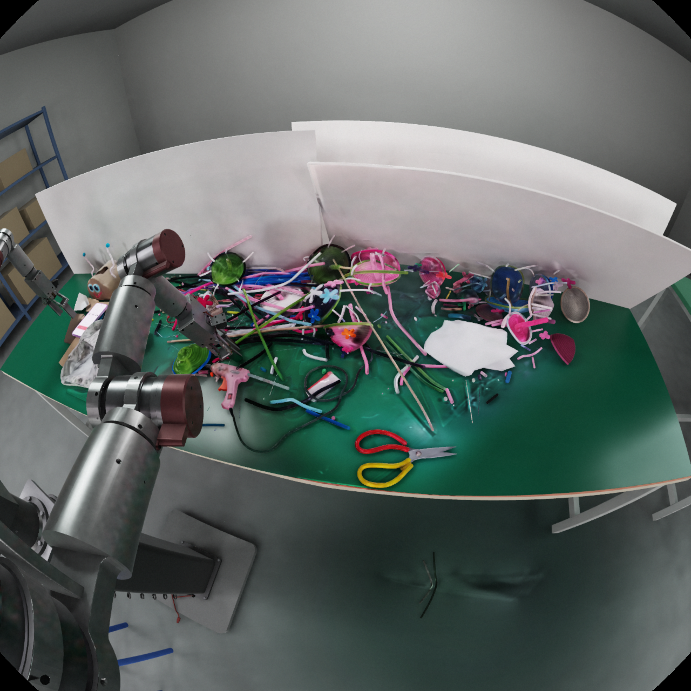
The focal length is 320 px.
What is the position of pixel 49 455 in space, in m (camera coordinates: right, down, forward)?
(-1.776, 0.662, 1.238)

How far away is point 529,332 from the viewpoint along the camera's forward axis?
744mm

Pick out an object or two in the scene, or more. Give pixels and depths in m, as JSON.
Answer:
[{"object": "white sheet", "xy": [452, 338], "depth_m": 0.773}, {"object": "brown bug craft", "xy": [104, 290], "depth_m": 0.906}, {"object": "pink bowl", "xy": [341, 333], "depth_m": 0.713}, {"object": "scissors", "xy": [419, 454], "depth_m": 0.582}]

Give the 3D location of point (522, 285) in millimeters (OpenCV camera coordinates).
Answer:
(493, -166, 784)

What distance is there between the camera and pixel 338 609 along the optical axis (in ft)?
2.980

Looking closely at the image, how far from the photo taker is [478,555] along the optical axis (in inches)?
39.95

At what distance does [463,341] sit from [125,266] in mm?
744

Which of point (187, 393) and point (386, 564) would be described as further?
point (386, 564)

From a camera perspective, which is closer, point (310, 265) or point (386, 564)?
point (310, 265)

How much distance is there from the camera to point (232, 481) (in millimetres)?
1255

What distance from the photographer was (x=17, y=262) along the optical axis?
51.6cm

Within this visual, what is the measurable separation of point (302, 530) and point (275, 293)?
0.927m

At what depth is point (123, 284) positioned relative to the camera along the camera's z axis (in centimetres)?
37.4

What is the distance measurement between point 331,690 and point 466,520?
895 mm

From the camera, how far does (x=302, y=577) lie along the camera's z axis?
99.4 centimetres

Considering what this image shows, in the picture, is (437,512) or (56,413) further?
(56,413)

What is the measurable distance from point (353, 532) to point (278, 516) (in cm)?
31.1

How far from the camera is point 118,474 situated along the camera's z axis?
20.2cm
